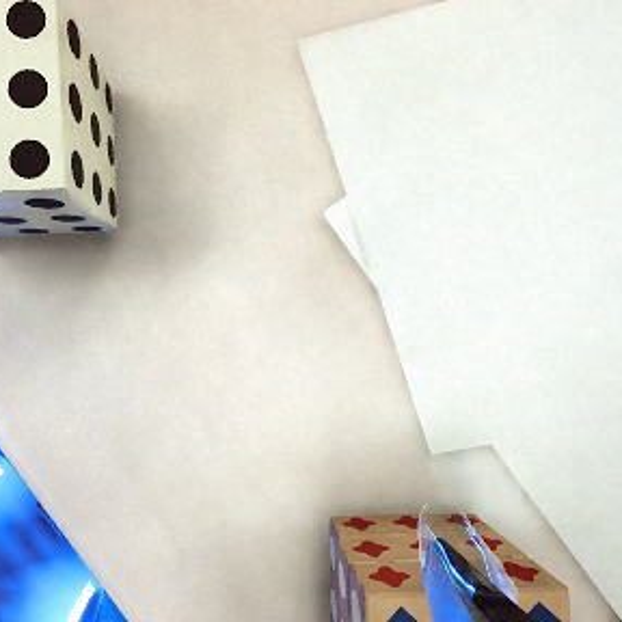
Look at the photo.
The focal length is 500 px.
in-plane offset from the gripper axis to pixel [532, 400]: Right by 4.7 inches, then down by 0.8 inches.
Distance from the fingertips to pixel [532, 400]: 5.9 inches.
